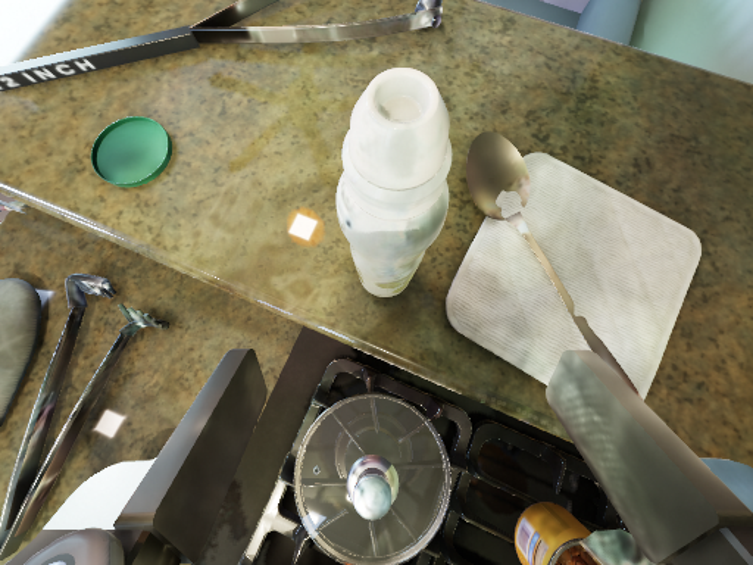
width check, the green lid @ (x=112, y=153) vs 200 millimetres: is it wider
True or false? Answer: false
How far does the glass lid @ (x=399, y=480) lie from the point of view of this shot? Answer: About 306 millimetres.
Between the grate @ (x=561, y=461) and the glass lid @ (x=399, y=480), how far is it? Answer: Just about 212 millimetres.
